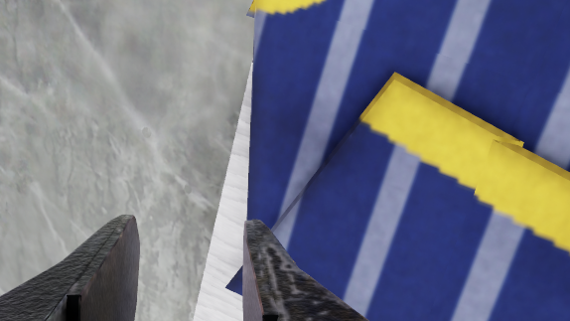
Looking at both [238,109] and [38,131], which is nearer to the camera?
[238,109]

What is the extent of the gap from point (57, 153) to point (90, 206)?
0.107 ft

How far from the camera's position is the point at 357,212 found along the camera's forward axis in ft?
0.569

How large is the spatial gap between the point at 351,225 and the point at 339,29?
1.97 inches

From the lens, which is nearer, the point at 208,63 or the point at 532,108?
the point at 532,108

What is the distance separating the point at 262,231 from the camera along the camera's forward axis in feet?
0.424

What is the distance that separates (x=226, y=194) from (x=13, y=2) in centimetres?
20.1

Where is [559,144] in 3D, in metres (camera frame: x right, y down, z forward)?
(0.062, -0.004, 0.156)

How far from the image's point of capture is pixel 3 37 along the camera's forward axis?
33.9 cm

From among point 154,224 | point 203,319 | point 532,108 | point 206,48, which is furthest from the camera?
point 154,224

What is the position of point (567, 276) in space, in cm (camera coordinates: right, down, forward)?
(6.5, 2.7, 15.8)

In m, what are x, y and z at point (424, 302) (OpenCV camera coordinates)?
(0.035, 0.036, 0.173)

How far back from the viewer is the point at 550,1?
0.490ft

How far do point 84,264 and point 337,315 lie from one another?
0.136 ft

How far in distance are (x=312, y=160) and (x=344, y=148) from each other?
0.012 meters

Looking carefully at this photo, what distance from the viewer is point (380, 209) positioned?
17.1cm

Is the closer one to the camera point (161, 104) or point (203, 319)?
point (203, 319)

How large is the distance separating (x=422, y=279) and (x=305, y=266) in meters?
0.031

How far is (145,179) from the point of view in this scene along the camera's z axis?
0.328 meters

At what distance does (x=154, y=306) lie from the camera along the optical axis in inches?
13.58

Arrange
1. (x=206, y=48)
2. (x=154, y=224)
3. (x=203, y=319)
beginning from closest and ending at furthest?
(x=203, y=319)
(x=206, y=48)
(x=154, y=224)

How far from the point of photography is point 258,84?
0.179 metres

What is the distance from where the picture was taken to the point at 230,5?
11.36 inches
